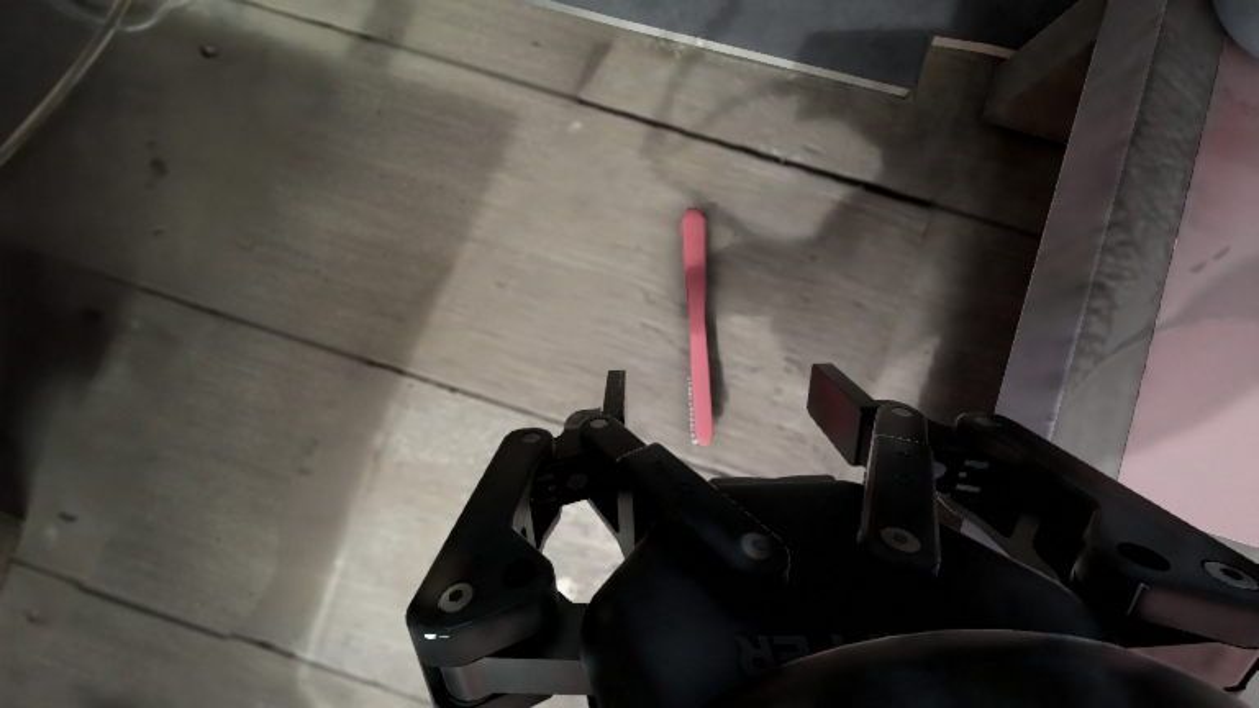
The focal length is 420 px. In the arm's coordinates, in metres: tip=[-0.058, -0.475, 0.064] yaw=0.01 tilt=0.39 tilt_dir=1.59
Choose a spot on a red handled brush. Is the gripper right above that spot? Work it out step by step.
Red handled brush: pixel (699, 430)
Going straight down, the gripper lands at: (697, 375)
Offset right in the image ≈ -0.001 m
Offset up in the image ≈ -0.027 m
Image right, in the arm's axes = (cos(yaw), sin(yaw)) = (cos(0.01), sin(0.01)) = (1.000, 0.010)
Image up, in the arm's axes = (-sin(yaw), cos(yaw)) = (-0.010, 1.000)
Move = offset right × image right + offset up × image up = -0.001 × (1.000, 0.010) + (-0.027) × (-0.010, 1.000) = (-0.001, -0.027) m
New position = tip + move = (-0.058, -0.475) + (-0.001, -0.027) = (-0.059, -0.502) m
Distance to move = √((-0.001)² + (-0.027)²) = 0.027 m
Lined up (within 0.02 m)? 0.027 ≥ 0.02, so no
